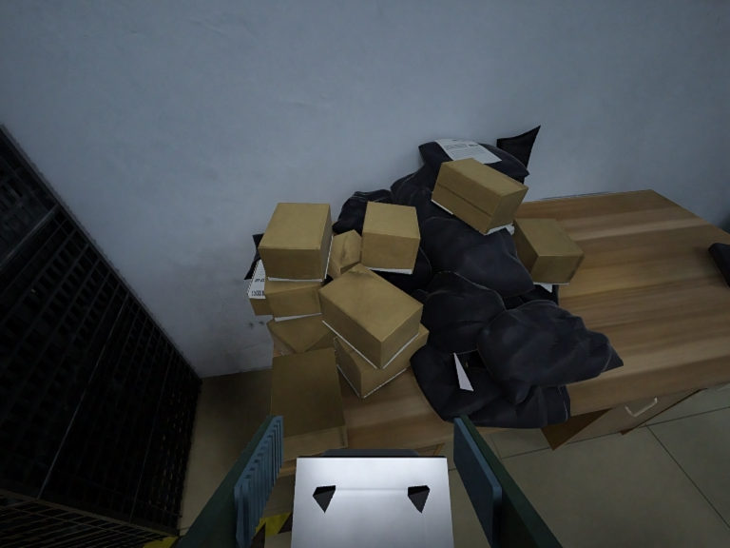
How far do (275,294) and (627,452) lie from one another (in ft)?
4.57

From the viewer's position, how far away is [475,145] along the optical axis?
707 mm

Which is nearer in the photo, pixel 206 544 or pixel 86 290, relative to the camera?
pixel 206 544

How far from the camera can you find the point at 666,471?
1.03m

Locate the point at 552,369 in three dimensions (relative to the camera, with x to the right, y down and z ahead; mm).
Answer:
(259, 132, 411)

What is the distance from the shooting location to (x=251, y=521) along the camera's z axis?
4.28 inches

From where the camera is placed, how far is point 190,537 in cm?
8.4

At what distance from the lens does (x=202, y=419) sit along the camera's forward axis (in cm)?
114.7

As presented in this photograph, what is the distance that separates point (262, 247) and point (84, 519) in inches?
29.98

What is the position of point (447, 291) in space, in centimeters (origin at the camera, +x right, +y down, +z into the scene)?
(12.9, 2.8, 46.8)

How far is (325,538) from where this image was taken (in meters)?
0.05

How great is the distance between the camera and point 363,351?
1.426 ft

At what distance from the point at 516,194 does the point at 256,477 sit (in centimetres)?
53.5

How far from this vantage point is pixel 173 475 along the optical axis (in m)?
0.95

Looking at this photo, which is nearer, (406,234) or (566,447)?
(406,234)

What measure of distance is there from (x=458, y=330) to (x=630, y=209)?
828 millimetres

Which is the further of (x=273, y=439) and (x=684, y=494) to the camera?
(x=684, y=494)
